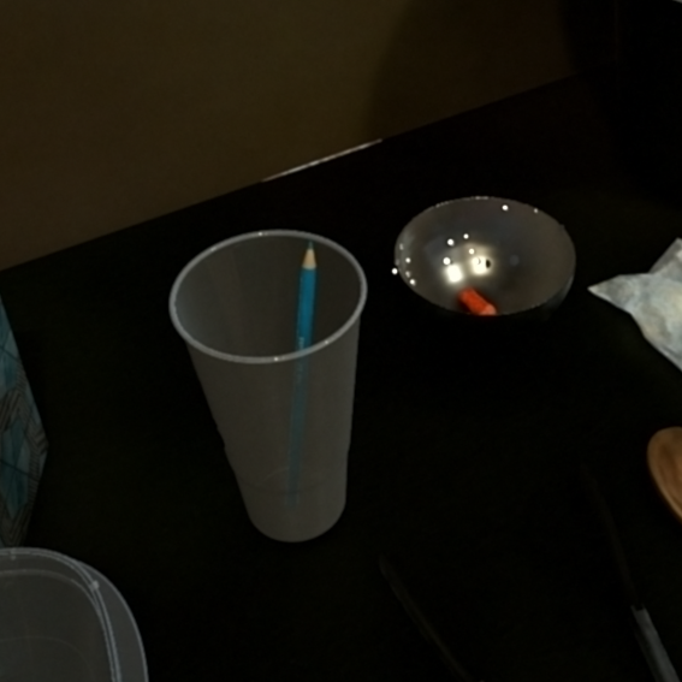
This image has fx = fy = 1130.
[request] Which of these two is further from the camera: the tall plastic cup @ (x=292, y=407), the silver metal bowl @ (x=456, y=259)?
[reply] silver metal bowl
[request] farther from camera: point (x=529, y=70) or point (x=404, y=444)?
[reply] point (x=529, y=70)
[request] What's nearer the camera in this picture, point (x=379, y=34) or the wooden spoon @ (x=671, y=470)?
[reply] wooden spoon @ (x=671, y=470)
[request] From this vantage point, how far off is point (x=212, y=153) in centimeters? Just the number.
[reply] 90.0
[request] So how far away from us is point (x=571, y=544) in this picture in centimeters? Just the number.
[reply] 65.9
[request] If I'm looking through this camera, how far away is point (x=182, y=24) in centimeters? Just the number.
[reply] 81.7
